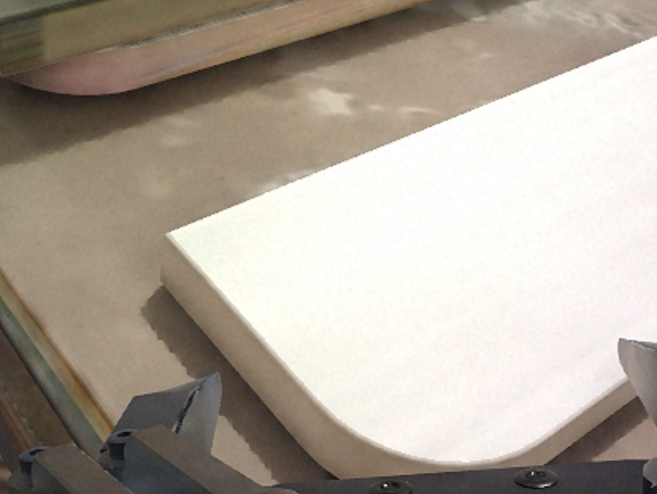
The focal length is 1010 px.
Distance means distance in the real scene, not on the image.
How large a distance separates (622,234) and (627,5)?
0.175 meters

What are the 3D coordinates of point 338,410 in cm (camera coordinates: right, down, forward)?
(0.2, 3.6, 22.6)

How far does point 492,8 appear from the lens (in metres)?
0.402

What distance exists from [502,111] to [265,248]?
0.103m

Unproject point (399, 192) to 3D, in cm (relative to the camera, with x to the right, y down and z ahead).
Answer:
(2.0, -1.5, 28.2)

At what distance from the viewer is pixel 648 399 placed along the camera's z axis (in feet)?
0.674

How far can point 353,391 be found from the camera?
0.231 m

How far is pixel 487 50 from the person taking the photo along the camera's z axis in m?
0.380

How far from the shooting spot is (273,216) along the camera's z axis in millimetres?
266

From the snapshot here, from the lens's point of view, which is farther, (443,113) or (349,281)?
(443,113)

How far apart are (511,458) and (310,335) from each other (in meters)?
0.054

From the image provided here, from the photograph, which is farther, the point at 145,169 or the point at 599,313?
the point at 145,169

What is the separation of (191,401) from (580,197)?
0.150 m

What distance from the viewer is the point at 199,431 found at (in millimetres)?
196

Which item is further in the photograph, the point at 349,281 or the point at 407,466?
the point at 349,281

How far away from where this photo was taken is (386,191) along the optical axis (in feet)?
0.924

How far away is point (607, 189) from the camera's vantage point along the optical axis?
0.300m

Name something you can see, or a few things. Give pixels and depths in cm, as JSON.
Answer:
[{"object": "wooden board", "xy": [49, 13], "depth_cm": 28.1}]
